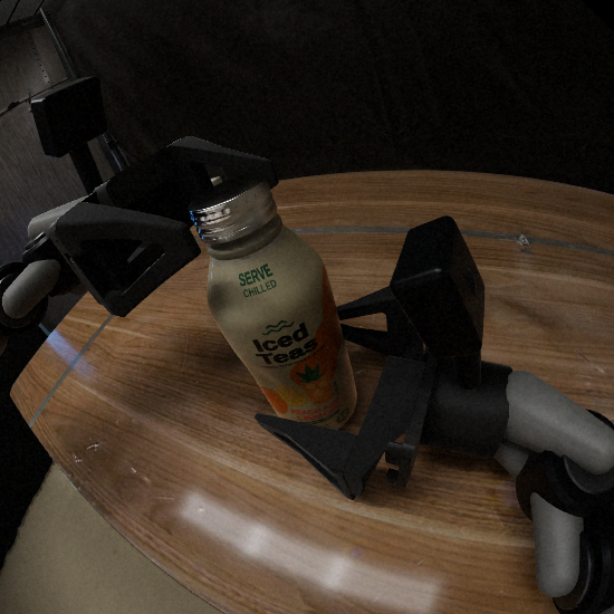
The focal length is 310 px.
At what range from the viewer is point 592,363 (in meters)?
0.194

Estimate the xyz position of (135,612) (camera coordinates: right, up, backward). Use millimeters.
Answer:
(-668, -1180, -629)

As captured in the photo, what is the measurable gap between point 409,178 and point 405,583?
2.031 feet

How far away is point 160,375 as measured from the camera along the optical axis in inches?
12.68

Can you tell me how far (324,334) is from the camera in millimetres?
160

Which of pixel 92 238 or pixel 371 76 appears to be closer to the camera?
pixel 92 238

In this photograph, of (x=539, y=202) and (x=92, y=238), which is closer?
(x=92, y=238)

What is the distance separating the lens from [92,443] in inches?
10.56

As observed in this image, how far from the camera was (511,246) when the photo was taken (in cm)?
33.6

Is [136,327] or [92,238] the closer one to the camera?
[92,238]

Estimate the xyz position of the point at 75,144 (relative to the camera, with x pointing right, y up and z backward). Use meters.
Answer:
(-0.136, 0.104, -0.131)

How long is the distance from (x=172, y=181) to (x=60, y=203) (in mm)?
1863

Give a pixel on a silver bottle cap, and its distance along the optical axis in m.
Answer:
[223,216], 0.117 m

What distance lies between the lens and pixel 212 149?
0.516 feet

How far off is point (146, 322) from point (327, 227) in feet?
1.020

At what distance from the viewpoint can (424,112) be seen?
0.494 metres

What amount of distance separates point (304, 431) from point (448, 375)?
0.082 m

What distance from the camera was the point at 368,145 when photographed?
1.911ft
